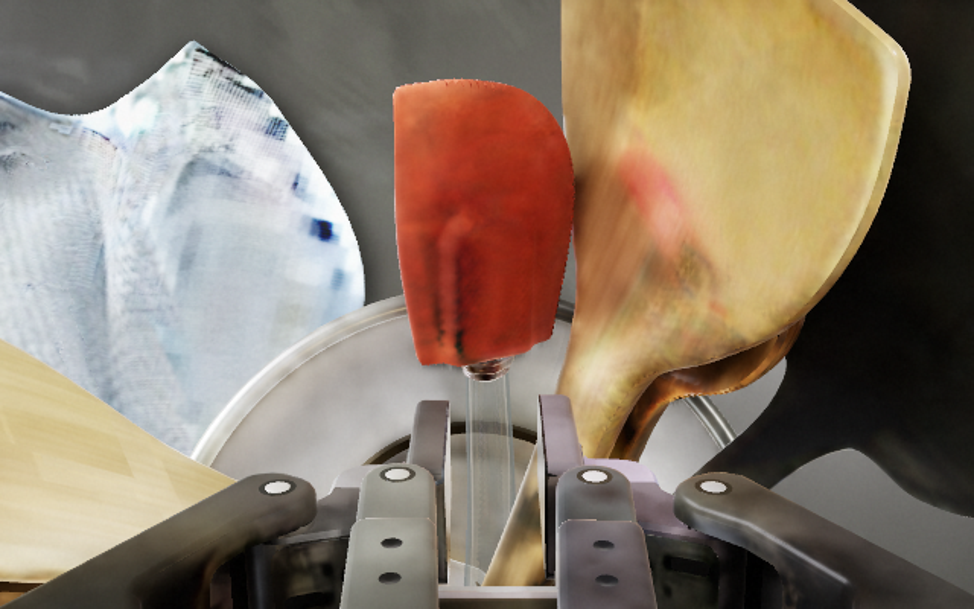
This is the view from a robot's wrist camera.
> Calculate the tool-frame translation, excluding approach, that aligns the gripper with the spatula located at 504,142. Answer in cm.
right 0.2, up 6.0
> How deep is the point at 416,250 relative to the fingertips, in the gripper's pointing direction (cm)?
1.7
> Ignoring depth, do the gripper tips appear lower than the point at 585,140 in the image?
yes
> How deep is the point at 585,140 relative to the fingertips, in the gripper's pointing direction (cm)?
2.1
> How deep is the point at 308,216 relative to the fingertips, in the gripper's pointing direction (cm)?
21.5
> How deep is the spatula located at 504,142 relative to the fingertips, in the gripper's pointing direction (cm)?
1.3
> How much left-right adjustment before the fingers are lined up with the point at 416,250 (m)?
left 0.016
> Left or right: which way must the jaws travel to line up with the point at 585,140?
right
